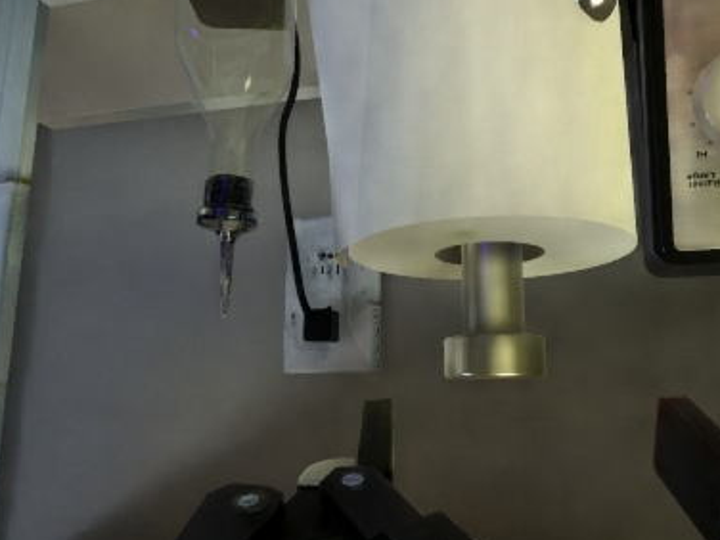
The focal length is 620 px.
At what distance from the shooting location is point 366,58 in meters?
0.211

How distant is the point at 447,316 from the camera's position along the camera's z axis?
1.490 feet

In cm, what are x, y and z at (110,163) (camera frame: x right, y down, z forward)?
(-22.2, -9.5, 57.8)

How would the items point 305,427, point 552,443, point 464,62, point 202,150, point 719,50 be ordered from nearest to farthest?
point 464,62, point 719,50, point 552,443, point 305,427, point 202,150

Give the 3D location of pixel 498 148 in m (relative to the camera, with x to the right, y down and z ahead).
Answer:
(0.041, -0.035, 0.176)

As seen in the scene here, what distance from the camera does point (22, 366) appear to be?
1.854 feet

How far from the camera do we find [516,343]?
0.650ft

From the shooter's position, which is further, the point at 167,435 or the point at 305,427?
the point at 167,435

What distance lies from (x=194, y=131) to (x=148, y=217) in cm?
8.5

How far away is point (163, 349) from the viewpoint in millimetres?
524

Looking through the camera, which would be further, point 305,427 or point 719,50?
point 305,427

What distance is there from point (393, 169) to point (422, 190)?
0.014 meters

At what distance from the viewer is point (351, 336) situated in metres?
0.469

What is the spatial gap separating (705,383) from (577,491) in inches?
4.39

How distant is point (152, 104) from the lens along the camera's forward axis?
20.93 inches

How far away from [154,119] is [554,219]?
0.478 m

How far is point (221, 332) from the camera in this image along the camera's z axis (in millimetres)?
511
